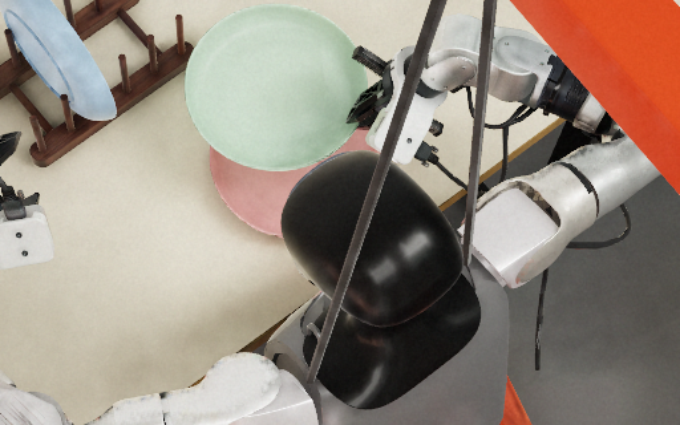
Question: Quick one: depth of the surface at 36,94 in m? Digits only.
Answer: 1.79

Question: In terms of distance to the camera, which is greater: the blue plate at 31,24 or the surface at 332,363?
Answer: blue plate at 31,24

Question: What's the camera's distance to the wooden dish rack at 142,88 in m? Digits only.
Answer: 1.78

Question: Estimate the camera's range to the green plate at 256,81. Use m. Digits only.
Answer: 1.72

